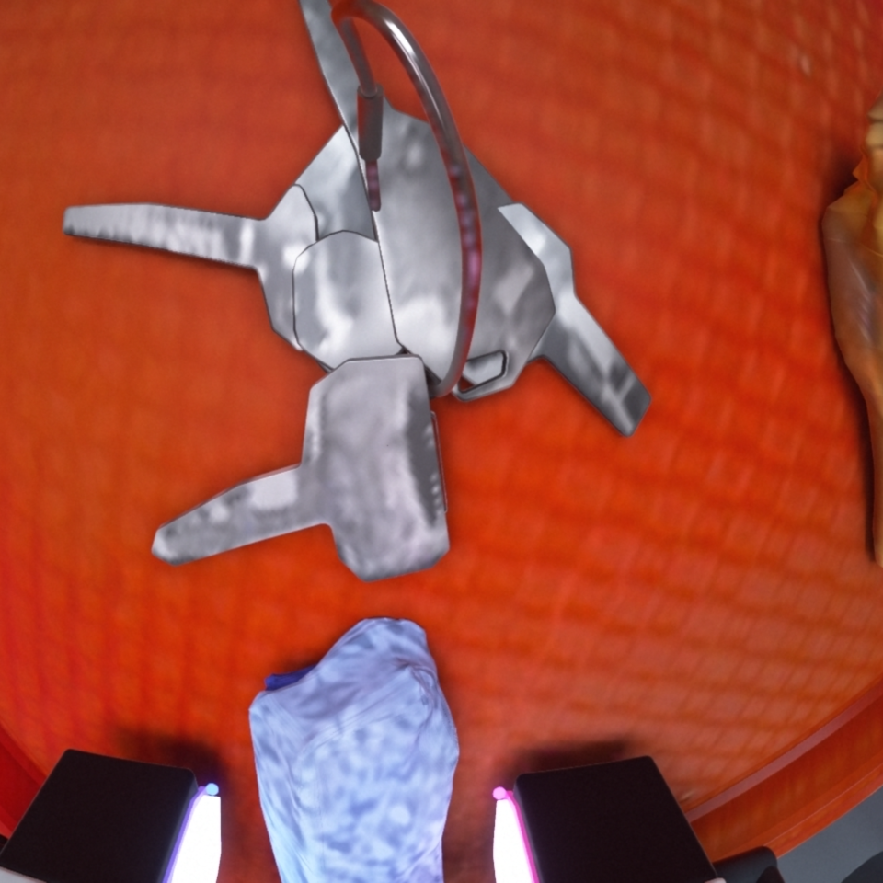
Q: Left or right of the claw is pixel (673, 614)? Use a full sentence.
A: Relative to my fingers, pixel (673, 614) is on my right.
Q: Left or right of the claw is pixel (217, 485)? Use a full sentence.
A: Relative to my fingers, pixel (217, 485) is on my left.
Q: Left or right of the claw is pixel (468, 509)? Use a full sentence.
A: Relative to my fingers, pixel (468, 509) is on my right.
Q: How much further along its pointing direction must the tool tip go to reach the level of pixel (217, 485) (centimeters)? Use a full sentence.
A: Depth-wise, along the approach, pixel (217, 485) lies in front of the fingers by 1.1 centimeters.
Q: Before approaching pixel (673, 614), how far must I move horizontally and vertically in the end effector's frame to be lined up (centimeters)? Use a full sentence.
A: To center pixel (673, 614) on the tool axis, the gripper moves 5.5 centimeters to the right and 3.8 centimeters up.
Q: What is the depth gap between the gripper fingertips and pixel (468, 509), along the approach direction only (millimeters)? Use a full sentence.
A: Along where the gripper points, the separation between its tips and pixel (468, 509) is 9 millimeters.
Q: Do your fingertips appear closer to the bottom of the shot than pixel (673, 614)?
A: Yes.
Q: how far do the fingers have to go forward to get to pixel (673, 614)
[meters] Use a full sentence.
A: Ignoring sideways offset, pixel (673, 614) is ahead of the fingertips along the approach axis by 0.007 meters.
